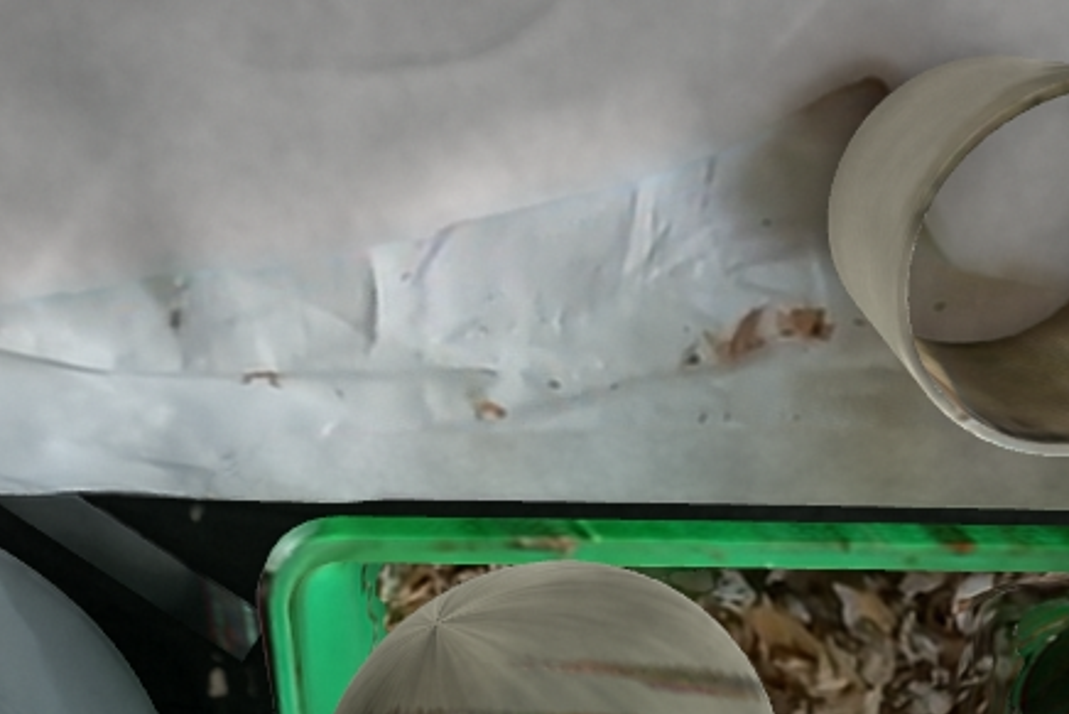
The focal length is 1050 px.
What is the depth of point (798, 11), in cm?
32.1
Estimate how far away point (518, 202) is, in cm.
34.3
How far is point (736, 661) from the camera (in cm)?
18.7
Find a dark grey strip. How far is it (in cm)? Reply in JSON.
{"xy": [57, 518], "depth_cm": 39.3}
